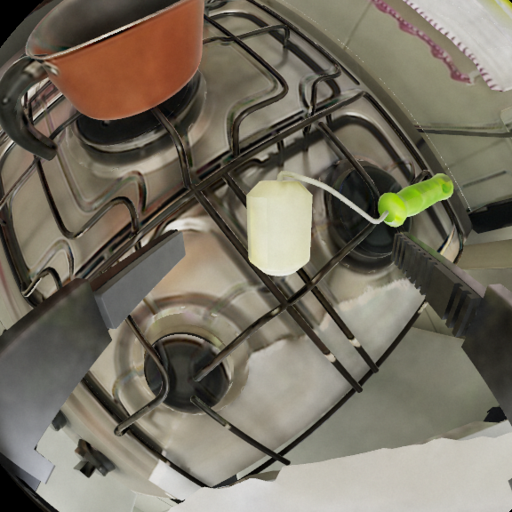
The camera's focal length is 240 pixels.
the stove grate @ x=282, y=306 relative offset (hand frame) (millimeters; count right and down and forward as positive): -4, 69, 56
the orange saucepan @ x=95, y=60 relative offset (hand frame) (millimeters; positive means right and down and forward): -112, -110, 16
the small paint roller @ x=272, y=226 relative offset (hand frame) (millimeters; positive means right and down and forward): -8, -1, 23
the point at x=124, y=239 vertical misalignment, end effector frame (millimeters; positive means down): 21
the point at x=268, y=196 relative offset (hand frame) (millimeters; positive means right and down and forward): -10, -16, 24
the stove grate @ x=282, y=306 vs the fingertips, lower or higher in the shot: lower
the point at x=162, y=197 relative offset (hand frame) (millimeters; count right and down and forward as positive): -108, -8, 92
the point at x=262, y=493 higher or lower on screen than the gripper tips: lower
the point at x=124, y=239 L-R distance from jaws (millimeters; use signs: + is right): -138
